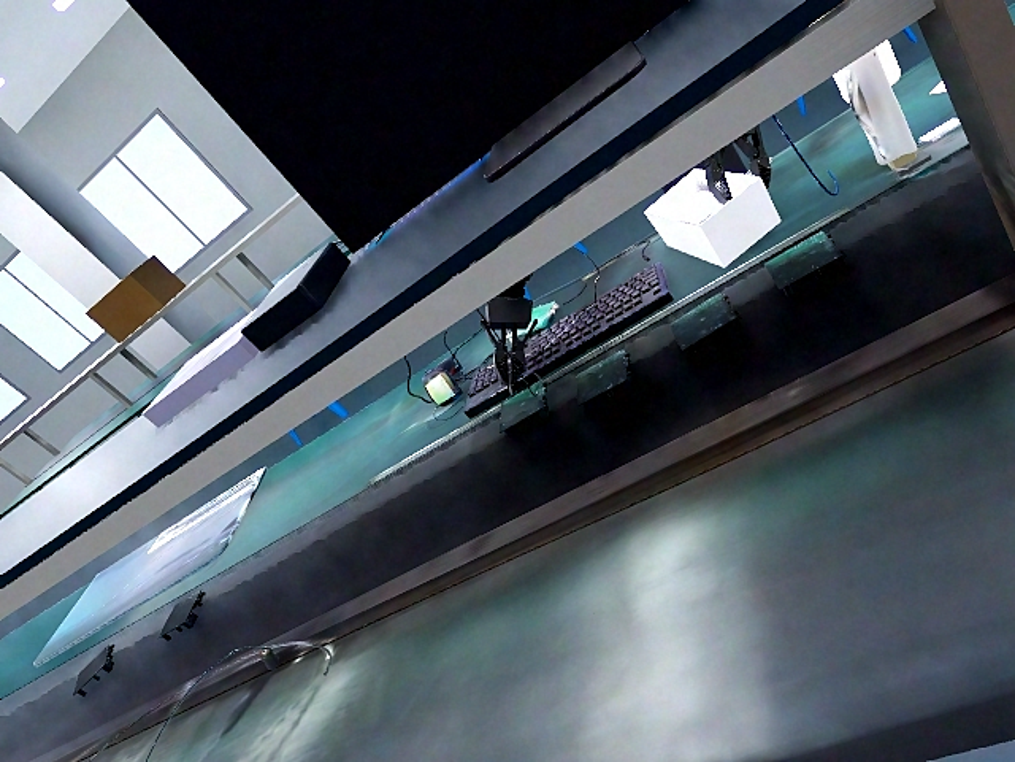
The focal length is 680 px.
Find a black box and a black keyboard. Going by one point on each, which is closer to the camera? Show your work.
Black box: pixel (294, 294), depth ≈ 92.2 cm
Black keyboard: pixel (625, 302), depth ≈ 121.9 cm
Comparison: 92.2 < 121.9
Answer: black box
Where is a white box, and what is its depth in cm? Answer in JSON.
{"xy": [723, 243], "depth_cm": 112.3}
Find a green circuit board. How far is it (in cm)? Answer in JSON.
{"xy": [790, 267], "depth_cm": 98.9}
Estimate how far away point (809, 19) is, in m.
0.56
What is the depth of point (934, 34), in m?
0.59
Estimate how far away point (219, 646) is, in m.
1.31
